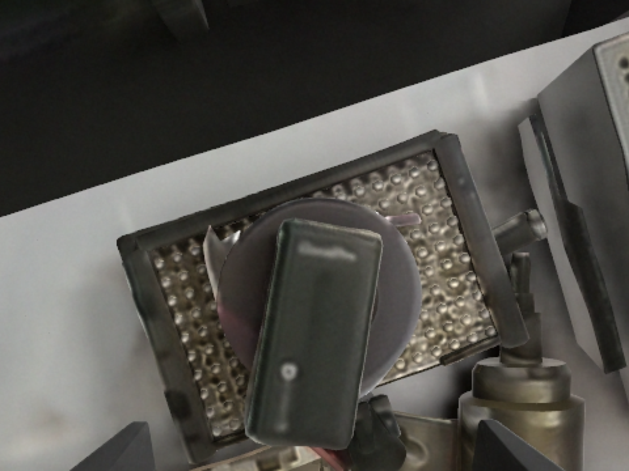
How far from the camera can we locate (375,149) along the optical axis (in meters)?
0.275

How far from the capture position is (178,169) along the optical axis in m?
0.272

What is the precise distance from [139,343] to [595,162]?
0.738 ft

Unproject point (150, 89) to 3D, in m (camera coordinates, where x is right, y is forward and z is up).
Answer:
(-0.205, 0.663, 0.182)

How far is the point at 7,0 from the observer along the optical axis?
62.5cm

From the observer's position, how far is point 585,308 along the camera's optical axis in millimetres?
231

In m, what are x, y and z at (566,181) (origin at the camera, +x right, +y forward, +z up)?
(0.125, 0.269, 0.027)

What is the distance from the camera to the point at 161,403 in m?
0.274

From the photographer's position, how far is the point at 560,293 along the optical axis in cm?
28.0

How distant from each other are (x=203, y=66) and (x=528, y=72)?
47.9 centimetres

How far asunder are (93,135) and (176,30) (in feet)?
0.546

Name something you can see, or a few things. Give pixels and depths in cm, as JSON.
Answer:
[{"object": "dark rectangular box", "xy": [317, 304], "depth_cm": 17.7}]

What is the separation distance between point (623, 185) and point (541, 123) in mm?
102

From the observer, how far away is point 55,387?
27.2 centimetres

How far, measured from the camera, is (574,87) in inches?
8.26

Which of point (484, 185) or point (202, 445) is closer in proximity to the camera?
point (202, 445)

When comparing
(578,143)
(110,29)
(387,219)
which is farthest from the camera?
(110,29)

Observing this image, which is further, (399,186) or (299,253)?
(399,186)
